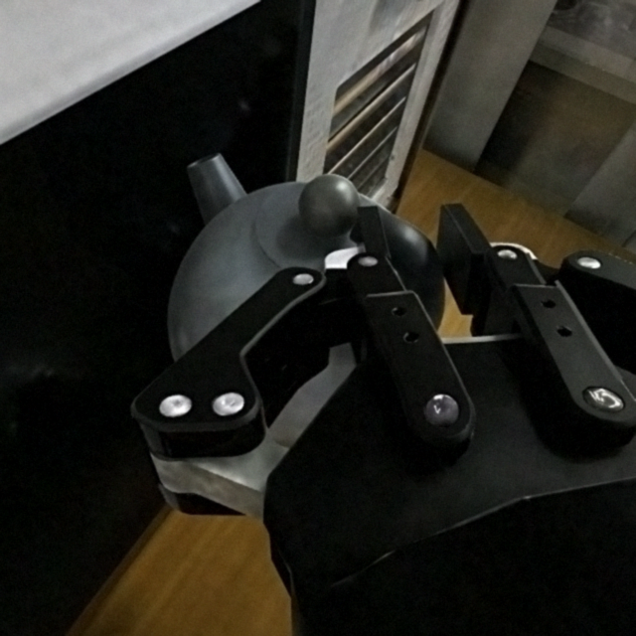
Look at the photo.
<question>In this photo, does the spot at pixel (362,15) lie less than 0.7 metres from the point the shot was taken from?
A: Yes
B: No</question>
<answer>A</answer>
<question>Find the real distance, not the image one, between the spot at pixel (362,15) and the spot at pixel (255,247).
A: 0.329 metres
B: 0.198 metres</question>
<answer>B</answer>
<question>For this image, determine the depth of the spot at pixel (475,240).
A: 0.139 metres
B: 0.076 metres</question>
<answer>A</answer>
<question>Is the distance from the camera to the spot at pixel (277,219) smaller than the distance from the camera to the spot at pixel (620,347)?
A: Yes
B: No</question>
<answer>B</answer>
